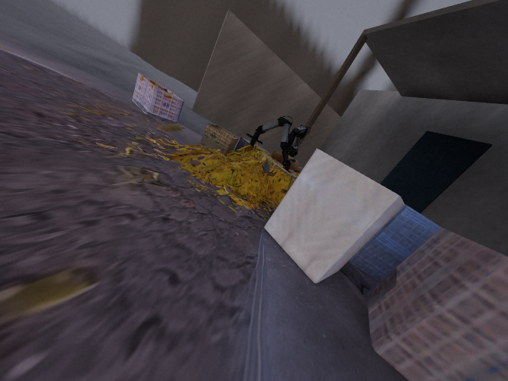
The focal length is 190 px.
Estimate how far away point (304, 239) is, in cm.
107.8
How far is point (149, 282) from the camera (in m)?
0.632
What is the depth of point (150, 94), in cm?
199.9
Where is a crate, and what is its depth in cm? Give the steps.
Position in the image: (348, 198)
Edges: (285, 251), (362, 174)
Size in the image = √((362 - 285)² + (251 - 174)²) = 109 px
Physical size ≈ 58.5 cm
Distance = focal length × physical size / size in the image = 190 × 58.5 / 109 = 102.0 cm
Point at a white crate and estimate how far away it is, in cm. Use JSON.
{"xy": [147, 99], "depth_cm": 204.2}
